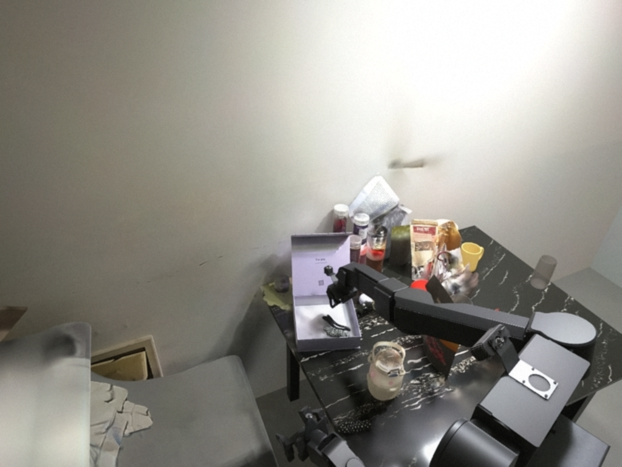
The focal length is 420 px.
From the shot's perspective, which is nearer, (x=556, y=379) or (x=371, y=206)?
(x=556, y=379)

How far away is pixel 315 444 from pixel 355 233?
837 mm

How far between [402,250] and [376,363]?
2.274ft

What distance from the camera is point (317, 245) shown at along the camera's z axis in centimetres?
160.5

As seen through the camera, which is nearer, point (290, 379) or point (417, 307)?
point (417, 307)

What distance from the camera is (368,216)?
166.3 cm

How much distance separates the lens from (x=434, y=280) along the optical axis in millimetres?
1395

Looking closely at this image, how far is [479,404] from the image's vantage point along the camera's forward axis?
0.766 m

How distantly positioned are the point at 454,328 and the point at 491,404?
11.88 inches

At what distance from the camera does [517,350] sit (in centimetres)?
97.6

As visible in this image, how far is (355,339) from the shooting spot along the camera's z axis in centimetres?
145.3

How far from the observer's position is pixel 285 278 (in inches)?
66.80

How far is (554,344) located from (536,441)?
254mm

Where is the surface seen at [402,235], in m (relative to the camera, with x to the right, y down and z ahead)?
(0.397, 0.009, 1.805)

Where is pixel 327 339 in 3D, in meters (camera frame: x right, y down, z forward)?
(0.056, 0.367, 1.441)

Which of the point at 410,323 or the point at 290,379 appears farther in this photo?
the point at 290,379

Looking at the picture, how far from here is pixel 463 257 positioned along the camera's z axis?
1.818 metres
